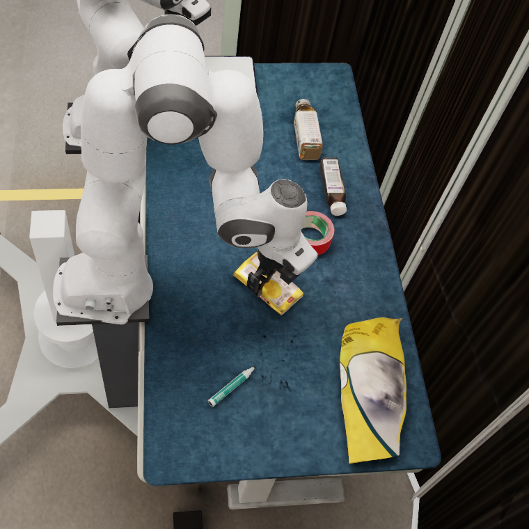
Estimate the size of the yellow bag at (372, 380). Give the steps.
True size ≈ 29.8 cm
Endpoints: (369, 319), (377, 459)
Size in the image = √((377 − 369)² + (459 − 319)²) = 140 px
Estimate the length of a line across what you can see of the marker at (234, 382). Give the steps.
True size ≈ 13.2 cm
Endpoints: (209, 404), (255, 366)
Size in the image = √((255 − 209)² + (404 − 366)²) = 60 px
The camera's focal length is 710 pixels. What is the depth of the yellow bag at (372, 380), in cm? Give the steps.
Depth = focal length × true size ÷ size in the image = 710 × 29.8 ÷ 140 = 151.1 cm
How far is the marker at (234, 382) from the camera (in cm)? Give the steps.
Depth = focal length × true size ÷ size in the image = 710 × 13.2 ÷ 60 = 156.2 cm
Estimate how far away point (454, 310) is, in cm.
170.8
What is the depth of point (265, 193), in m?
1.353
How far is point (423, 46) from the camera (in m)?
1.971
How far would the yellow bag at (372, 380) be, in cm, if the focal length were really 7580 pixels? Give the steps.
Depth = focal length × true size ÷ size in the image = 7580 × 29.8 ÷ 140 = 1613.5 cm
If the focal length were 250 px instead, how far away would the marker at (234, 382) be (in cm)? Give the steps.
Depth = focal length × true size ÷ size in the image = 250 × 13.2 ÷ 60 = 55.0 cm
